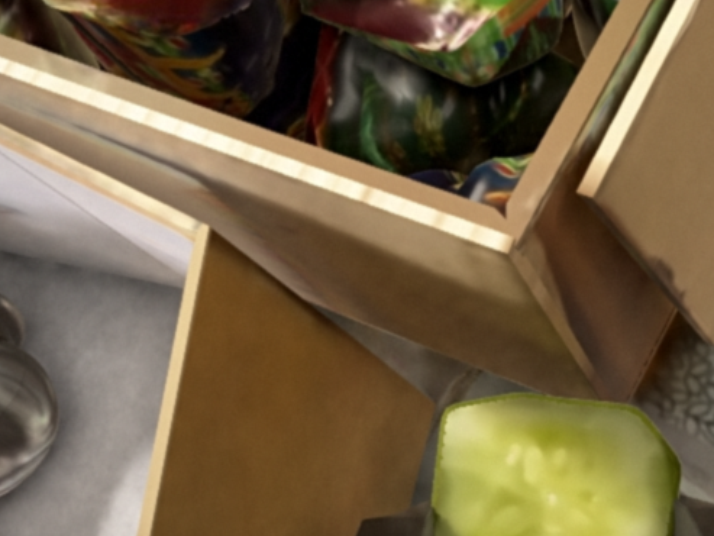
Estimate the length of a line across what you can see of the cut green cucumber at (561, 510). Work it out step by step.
Actual size ≈ 4.8 cm
Edges: (431, 505), (674, 516)
Apparent size = √((674 − 431)² + (516 − 505)²) = 243 px
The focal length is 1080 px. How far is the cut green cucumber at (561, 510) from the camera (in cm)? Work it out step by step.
Distance = focal length × actual size ÷ apparent size = 1080 × 4.8 ÷ 243 = 21.3 cm
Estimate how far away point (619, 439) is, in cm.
21.9
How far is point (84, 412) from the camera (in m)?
0.34
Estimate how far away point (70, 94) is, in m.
0.20
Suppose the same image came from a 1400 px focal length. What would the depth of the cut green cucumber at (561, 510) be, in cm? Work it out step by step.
Distance = focal length × actual size ÷ apparent size = 1400 × 4.8 ÷ 243 = 27.7 cm
